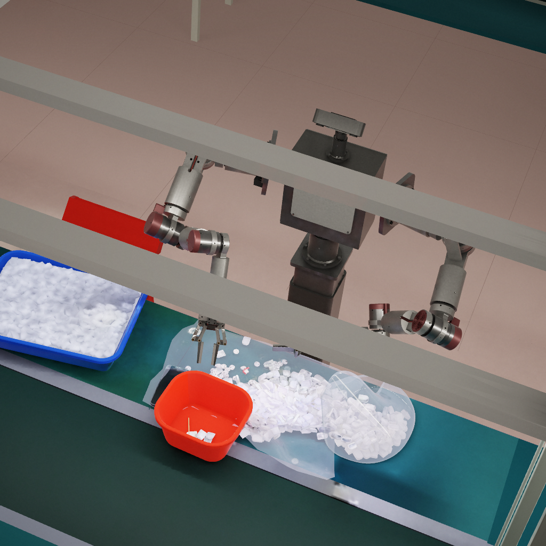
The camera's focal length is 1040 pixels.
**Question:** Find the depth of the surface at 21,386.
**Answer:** 3.14 m

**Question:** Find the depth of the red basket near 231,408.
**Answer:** 3.08 m

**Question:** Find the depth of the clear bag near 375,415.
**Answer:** 3.00 m

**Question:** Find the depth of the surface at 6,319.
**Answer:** 3.20 m

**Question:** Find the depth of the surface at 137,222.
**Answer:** 3.73 m

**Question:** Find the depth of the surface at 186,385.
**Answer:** 3.08 m

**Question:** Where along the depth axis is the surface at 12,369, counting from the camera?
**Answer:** 3.18 m

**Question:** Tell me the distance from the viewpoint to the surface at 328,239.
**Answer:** 3.33 m

